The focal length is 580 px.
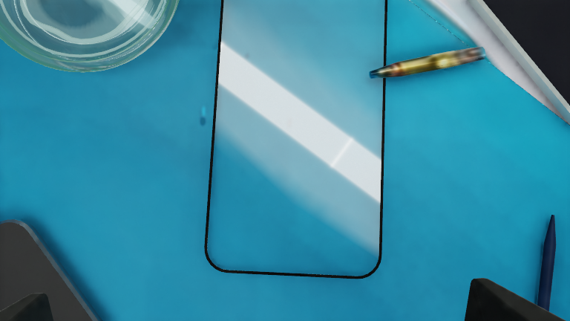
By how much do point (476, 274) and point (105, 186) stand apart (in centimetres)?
15.5

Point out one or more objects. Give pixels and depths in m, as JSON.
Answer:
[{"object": "dark blue thin pick", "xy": [548, 270], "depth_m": 0.231}]

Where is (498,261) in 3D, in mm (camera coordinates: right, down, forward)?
(87, 41, 235)

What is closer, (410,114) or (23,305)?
(23,305)

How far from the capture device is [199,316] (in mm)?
227

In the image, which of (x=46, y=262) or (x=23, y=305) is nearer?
(x=23, y=305)

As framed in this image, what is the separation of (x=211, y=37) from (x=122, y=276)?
0.105 meters

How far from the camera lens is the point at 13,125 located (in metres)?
0.235

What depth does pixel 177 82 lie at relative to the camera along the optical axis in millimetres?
241

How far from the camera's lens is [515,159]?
24.2cm

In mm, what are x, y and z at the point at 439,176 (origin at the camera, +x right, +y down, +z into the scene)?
(64, 7, 240)

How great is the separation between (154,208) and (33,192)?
48 millimetres

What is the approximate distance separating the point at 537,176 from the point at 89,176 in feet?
0.608

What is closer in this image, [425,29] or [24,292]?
[24,292]

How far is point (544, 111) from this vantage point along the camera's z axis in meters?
0.246

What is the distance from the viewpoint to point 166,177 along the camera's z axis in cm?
23.4

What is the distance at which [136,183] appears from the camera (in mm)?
234

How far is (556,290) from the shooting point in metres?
0.235
